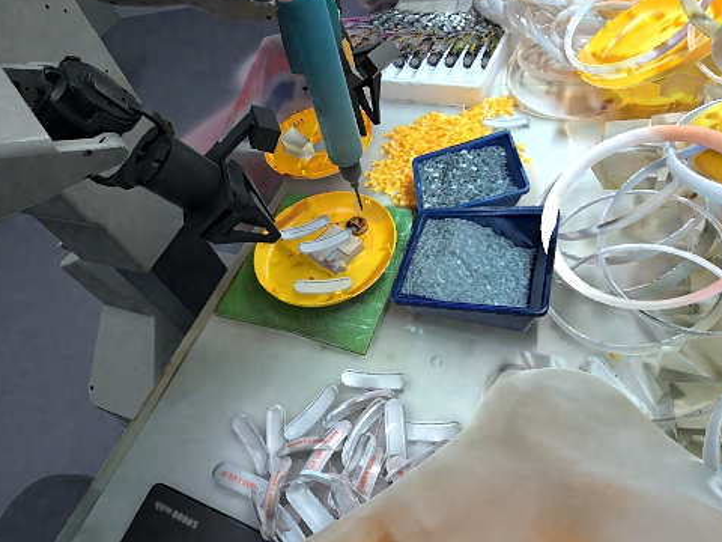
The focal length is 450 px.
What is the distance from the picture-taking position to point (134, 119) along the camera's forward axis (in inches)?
14.41

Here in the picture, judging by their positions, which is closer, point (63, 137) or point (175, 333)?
point (63, 137)

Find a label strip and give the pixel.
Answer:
(300, 428)

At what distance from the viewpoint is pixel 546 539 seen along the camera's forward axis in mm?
210

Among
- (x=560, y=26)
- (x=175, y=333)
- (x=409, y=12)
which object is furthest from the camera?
(x=175, y=333)

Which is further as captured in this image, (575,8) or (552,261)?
(575,8)

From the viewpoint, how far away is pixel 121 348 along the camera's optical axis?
40.30 inches

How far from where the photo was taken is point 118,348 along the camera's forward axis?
1.027m

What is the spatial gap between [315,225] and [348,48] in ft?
0.963

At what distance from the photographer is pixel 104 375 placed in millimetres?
1036

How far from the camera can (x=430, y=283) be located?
507 mm

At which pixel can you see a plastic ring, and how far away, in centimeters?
[594,155], 47.9 centimeters

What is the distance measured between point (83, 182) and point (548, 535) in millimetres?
620

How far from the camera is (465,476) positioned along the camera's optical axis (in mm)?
276

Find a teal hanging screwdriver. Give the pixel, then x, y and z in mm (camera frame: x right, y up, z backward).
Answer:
(307, 57), at (-42, 164, -343)

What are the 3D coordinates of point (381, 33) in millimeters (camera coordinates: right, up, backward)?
(39, 471, -887)

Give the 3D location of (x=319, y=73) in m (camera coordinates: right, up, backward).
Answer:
(-0.033, 0.157, -0.352)

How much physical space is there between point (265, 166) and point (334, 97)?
759 millimetres

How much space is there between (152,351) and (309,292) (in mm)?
607

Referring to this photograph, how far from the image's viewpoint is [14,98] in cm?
31.1
